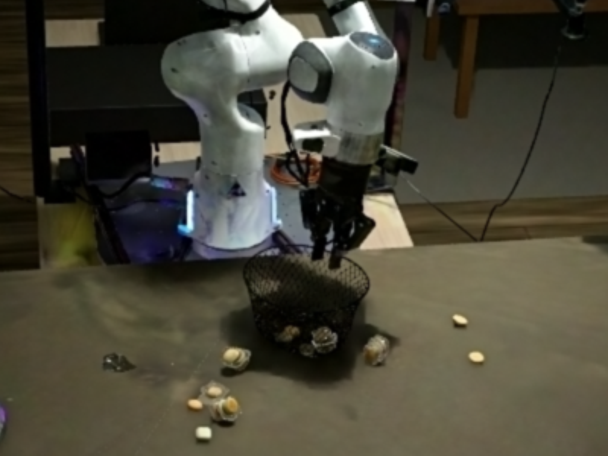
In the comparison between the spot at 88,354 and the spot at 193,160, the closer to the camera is the spot at 88,354.
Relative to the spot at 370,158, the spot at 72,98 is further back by 86cm.
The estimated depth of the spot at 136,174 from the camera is 279cm.
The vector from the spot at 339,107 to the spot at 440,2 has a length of 62cm.
